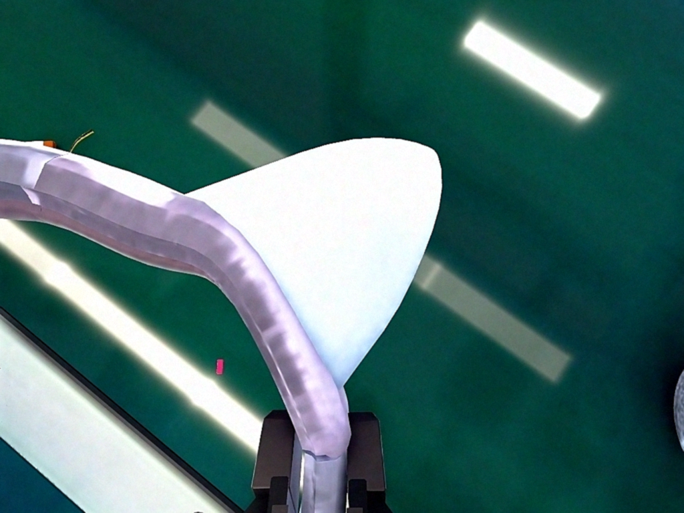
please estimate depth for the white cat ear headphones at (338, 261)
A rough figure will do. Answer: About 10cm.
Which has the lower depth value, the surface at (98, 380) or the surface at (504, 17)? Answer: The surface at (98, 380).
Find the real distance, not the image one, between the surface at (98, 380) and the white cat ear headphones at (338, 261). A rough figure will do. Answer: About 18cm.
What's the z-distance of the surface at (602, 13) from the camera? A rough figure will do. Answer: About 26cm.
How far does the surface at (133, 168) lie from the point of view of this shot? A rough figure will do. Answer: About 24cm.
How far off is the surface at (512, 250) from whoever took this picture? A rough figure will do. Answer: About 23cm.
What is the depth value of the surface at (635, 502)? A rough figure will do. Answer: About 20cm.
